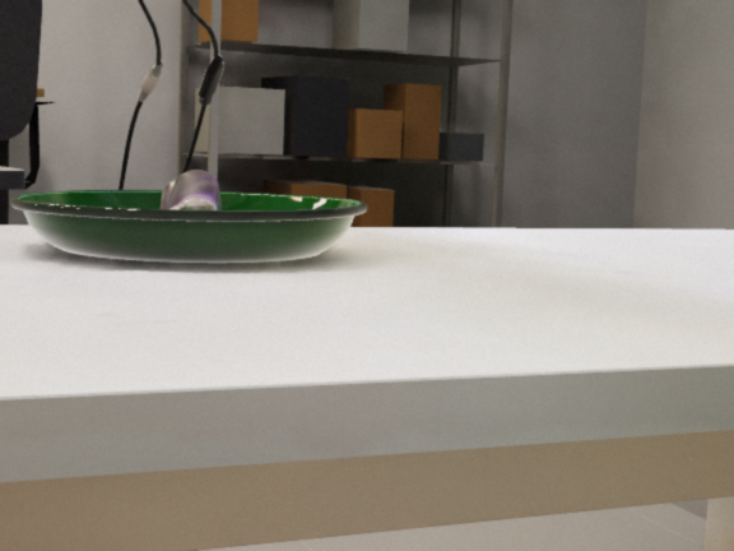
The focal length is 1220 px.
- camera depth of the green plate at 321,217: 71.2 cm.
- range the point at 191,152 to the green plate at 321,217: 46.8 cm.
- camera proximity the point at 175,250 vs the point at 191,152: The point at 175,250.
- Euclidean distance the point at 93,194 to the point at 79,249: 14.5 cm.
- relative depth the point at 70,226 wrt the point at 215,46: -32.8 cm.
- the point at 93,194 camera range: 85.0 cm.
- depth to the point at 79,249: 71.3 cm.
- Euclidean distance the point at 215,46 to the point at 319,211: 36.5 cm.
